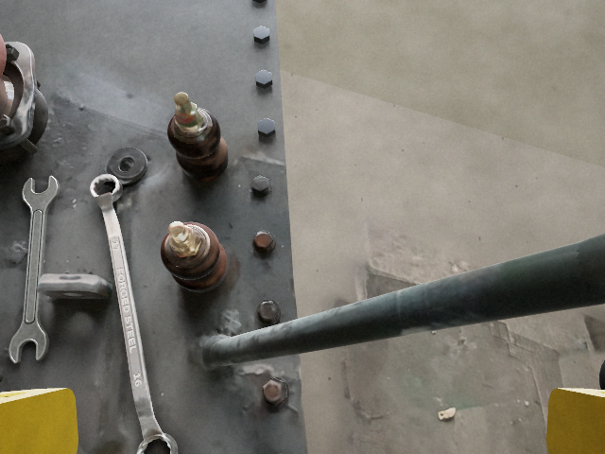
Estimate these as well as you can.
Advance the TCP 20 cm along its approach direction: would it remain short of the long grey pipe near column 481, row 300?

no

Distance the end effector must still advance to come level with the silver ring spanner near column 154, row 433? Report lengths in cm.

23.3 cm in the pointing direction.

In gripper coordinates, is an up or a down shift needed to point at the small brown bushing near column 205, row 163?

It's up.

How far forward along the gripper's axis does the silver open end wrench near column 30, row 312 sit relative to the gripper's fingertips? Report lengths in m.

Looks like 0.283 m.

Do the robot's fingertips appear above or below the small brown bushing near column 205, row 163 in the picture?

In the picture, the robot's fingertips are below the small brown bushing near column 205, row 163.

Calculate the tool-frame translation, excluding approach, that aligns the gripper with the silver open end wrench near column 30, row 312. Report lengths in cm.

It's 24.5 cm left and 7.8 cm down in the gripper's frame.

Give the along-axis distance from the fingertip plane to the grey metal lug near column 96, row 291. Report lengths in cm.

Something like 27.0 cm.

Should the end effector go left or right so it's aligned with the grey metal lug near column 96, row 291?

That's left.

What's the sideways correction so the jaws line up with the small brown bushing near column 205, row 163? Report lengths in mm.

Probably 94 mm left.

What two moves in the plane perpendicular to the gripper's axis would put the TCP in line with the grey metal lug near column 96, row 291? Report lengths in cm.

To center the grey metal lug near column 96, row 291 on the tool axis, the gripper moves 17.8 cm left and 5.5 cm down.

